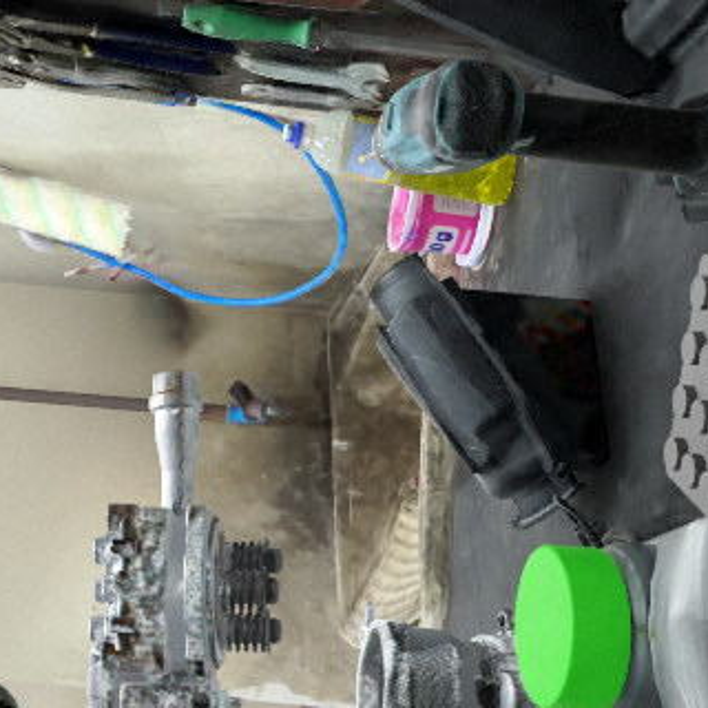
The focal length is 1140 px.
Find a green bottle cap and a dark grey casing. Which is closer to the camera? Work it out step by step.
Green bottle cap: pixel (585, 673), depth ≈ 28.1 cm
Dark grey casing: pixel (536, 377), depth ≈ 79.7 cm
Compare the depths: 28.1 < 79.7
Answer: green bottle cap
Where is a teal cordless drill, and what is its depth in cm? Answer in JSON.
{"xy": [479, 105], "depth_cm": 52.8}
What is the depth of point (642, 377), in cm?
73.6
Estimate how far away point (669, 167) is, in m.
0.568
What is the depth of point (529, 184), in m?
0.988
